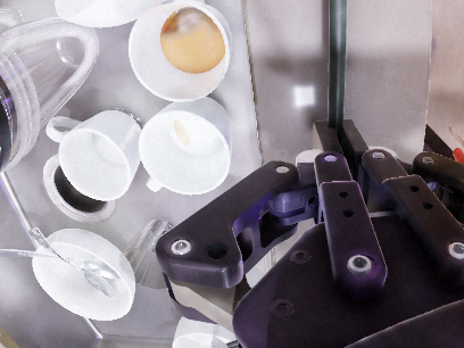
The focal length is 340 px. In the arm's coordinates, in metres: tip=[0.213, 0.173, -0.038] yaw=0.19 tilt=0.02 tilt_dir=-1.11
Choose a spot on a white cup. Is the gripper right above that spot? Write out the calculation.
White cup: at (191, 47)
Going straight down, the gripper lands at: (328, 133)
Offset right in the image ~ -0.103 m
Offset up in the image ~ 0.019 m
Image right, in the arm's axes = (cos(yaw), sin(yaw)) = (cos(0.19), sin(0.19)) = (0.982, 0.189)
Image up, in the arm's axes = (-sin(yaw), cos(yaw)) = (-0.189, 0.982)
Move = offset right * image right + offset up * image up = -0.103 * (0.982, 0.189) + 0.019 * (-0.189, 0.982) = (-0.105, -0.001) m
Goal = tip + move = (0.213, 0.173) + (-0.105, -0.001) = (0.108, 0.172) m
Length of the move = sqrt((-0.105)**2 + (-0.001)**2) = 0.105 m
Lined up (within 0.02 m)? 0.105 >= 0.02, so no
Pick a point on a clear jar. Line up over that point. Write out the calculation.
Clear jar: at (41, 67)
Going straight down, the gripper lands at: (328, 133)
Offset right in the image ~ -0.194 m
Offset up in the image ~ 0.039 m
Image right, in the arm's axes = (cos(yaw), sin(yaw)) = (cos(0.19), sin(0.19)) = (0.982, 0.189)
Image up, in the arm's axes = (-sin(yaw), cos(yaw)) = (-0.189, 0.982)
Move = offset right * image right + offset up * image up = -0.194 * (0.982, 0.189) + 0.039 * (-0.189, 0.982) = (-0.198, 0.002) m
Goal = tip + move = (0.213, 0.173) + (-0.198, 0.002) = (0.015, 0.175) m
Length of the move = sqrt((-0.198)**2 + 0.002**2) = 0.198 m
Lined up already (within 0.02 m)? 0.198 >= 0.02, so no
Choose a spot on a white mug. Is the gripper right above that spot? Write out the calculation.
White mug: at (180, 140)
Going straight down, the gripper lands at: (328, 133)
Offset right in the image ~ -0.132 m
Offset up in the image ~ -0.086 m
Image right, in the arm's axes = (cos(yaw), sin(yaw)) = (cos(0.19), sin(0.19)) = (0.982, 0.189)
Image up, in the arm's axes = (-sin(yaw), cos(yaw)) = (-0.189, 0.982)
Move = offset right * image right + offset up * image up = -0.132 * (0.982, 0.189) + (-0.086) * (-0.189, 0.982) = (-0.113, -0.109) m
Goal = tip + move = (0.213, 0.173) + (-0.113, -0.109) = (0.100, 0.064) m
Length of the move = sqrt((-0.113)**2 + (-0.109)**2) = 0.157 m
Lined up (within 0.02 m)? 0.157 >= 0.02, so no
